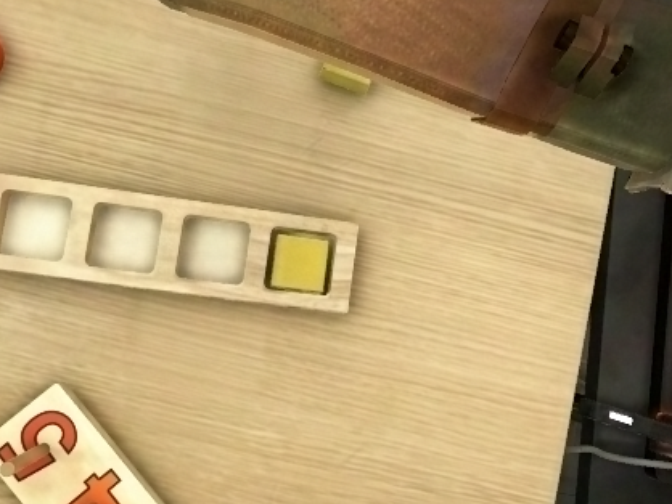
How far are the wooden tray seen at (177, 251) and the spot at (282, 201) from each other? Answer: 70mm
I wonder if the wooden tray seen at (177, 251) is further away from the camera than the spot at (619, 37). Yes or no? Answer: Yes
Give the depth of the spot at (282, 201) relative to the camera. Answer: 366mm
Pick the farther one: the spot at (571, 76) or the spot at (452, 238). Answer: The spot at (452, 238)
